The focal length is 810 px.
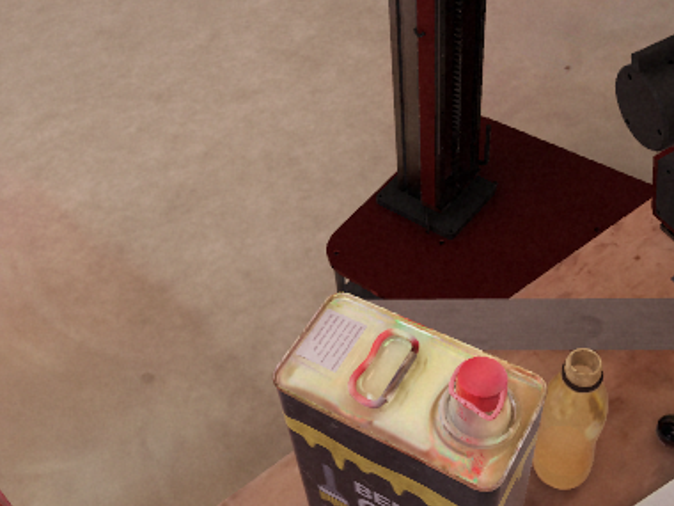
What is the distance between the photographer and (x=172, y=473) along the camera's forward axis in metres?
1.687

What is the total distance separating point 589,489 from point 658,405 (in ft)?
0.375

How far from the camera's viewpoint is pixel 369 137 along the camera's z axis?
7.577ft

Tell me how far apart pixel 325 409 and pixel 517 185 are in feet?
3.994

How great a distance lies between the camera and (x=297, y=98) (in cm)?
245.7

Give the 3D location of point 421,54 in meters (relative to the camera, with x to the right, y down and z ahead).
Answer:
(0.138, -0.326, 1.319)

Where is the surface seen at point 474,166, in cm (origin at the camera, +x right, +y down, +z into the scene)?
(27.3, -17.3, 160.6)

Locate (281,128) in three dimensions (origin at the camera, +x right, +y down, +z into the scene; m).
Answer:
(-0.164, -0.366, 2.371)

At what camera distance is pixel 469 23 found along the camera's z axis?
137.2cm

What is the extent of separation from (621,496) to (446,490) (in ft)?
0.939

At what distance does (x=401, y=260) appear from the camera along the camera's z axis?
156.0cm

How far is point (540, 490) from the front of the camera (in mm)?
734

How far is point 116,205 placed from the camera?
7.300 ft

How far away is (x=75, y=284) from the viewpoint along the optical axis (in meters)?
2.049

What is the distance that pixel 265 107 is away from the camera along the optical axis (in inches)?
96.20

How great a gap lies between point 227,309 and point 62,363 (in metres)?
0.398

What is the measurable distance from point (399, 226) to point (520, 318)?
775 millimetres

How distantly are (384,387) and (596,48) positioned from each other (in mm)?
2209
